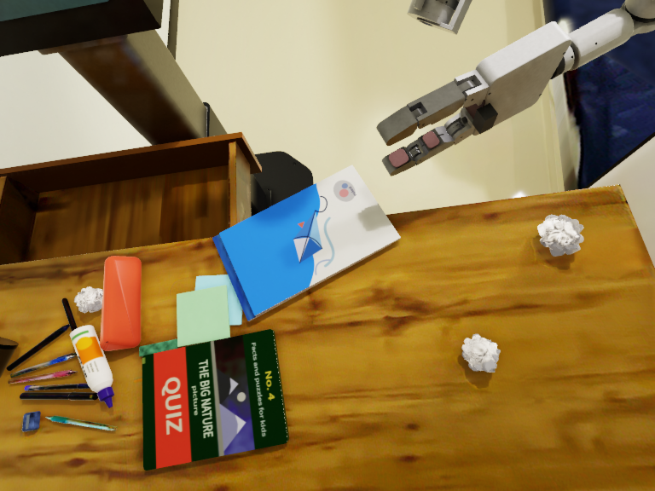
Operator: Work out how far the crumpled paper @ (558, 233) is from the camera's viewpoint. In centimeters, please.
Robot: 56.2 cm
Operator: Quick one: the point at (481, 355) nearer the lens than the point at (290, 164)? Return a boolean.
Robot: true
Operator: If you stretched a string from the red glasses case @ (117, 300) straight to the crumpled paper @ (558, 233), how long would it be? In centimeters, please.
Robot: 75.8 cm
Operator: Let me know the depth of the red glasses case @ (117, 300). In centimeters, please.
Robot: 61.8 cm
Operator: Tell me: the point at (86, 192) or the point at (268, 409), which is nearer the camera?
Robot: the point at (268, 409)
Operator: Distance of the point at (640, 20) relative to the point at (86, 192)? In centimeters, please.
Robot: 117.9 cm
